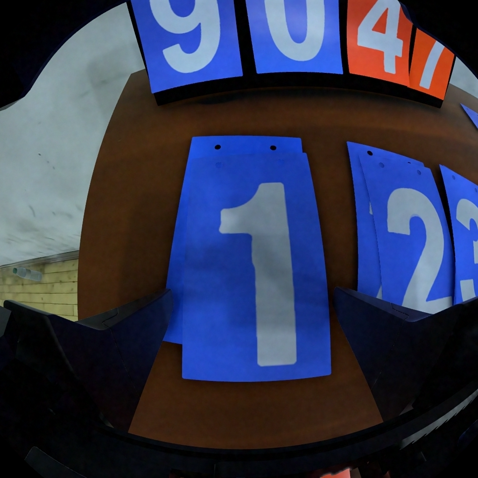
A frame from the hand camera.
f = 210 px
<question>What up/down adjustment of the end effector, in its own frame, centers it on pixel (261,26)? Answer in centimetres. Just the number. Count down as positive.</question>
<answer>-19.7</answer>
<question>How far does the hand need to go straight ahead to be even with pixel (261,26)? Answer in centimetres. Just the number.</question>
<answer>5.1</answer>
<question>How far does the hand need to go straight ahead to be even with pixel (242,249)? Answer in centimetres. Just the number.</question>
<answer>1.8</answer>
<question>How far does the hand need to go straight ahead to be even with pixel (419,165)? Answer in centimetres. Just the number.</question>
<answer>4.3</answer>
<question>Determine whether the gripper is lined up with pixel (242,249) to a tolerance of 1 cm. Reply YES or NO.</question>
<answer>NO</answer>
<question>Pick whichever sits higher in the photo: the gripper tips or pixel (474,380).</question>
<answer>the gripper tips</answer>
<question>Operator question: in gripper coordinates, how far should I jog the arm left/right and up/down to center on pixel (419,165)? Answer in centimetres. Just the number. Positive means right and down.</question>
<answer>14.5, -8.6</answer>
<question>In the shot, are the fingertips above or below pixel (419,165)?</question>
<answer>below</answer>
